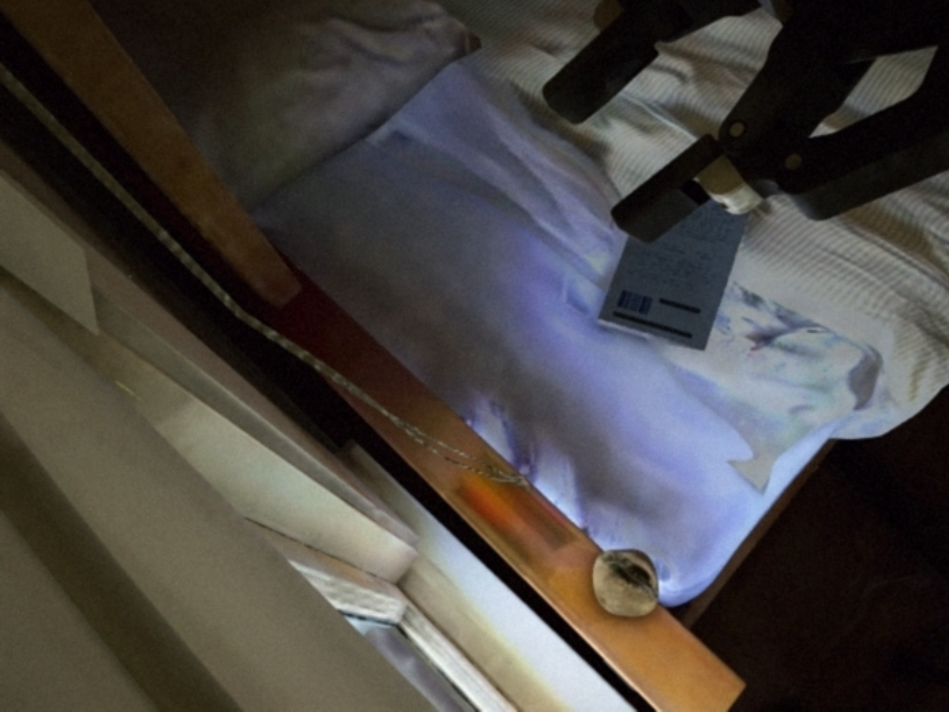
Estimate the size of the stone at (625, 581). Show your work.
Real span ≈ 5.2 cm
Opposite edges: (625, 550), (625, 615)
Span in the image = 615 - 550 = 65 px
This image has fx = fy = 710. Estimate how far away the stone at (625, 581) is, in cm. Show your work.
Distance = focal length · real span / span in the image = 710 · 5.2 / 65 = 56.8 cm
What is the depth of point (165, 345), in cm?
34.2
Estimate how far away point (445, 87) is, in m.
0.993
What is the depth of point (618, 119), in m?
0.928
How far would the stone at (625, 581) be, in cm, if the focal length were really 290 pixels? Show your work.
Distance = focal length · real span / span in the image = 290 · 5.2 / 65 = 23.2 cm
